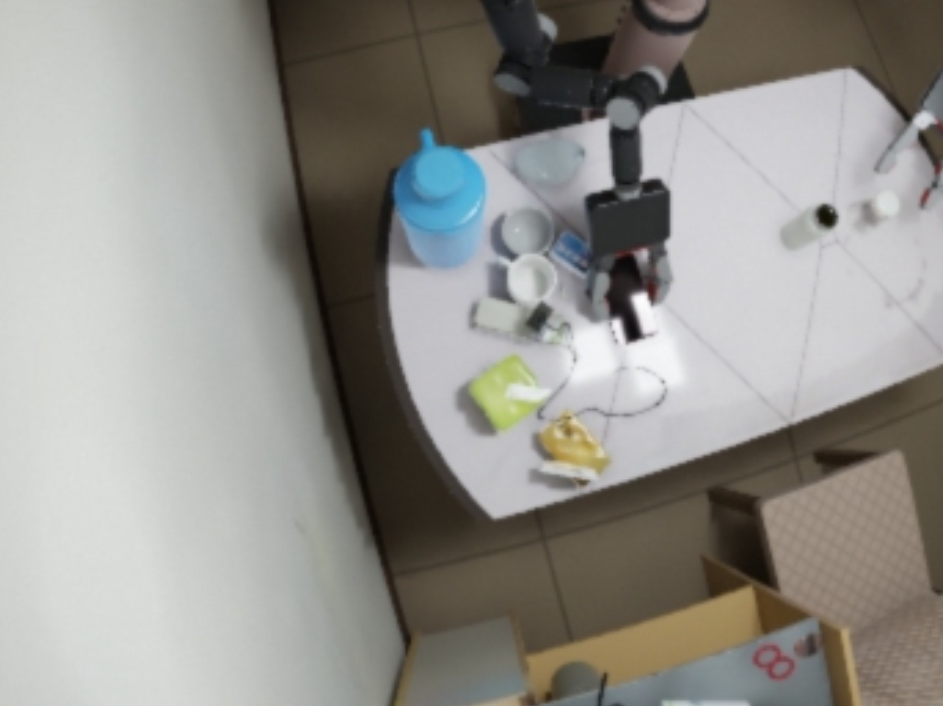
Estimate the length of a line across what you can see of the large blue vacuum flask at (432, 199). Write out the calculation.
Physical size ≈ 14.0 cm
Edge pixels: (394, 199), (485, 199)
Size in pixels = 485 − 394 = 91 px
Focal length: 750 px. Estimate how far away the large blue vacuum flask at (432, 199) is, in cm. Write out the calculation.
Depth = focal length × physical size / size in pixels = 750 × 14.0 / 91 = 115.4 cm
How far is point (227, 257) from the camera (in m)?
1.21
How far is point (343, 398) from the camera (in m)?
2.01
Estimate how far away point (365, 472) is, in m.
2.03
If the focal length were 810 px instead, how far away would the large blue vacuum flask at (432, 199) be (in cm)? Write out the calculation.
Depth = focal length × physical size / size in pixels = 810 × 14.0 / 91 = 124.6 cm
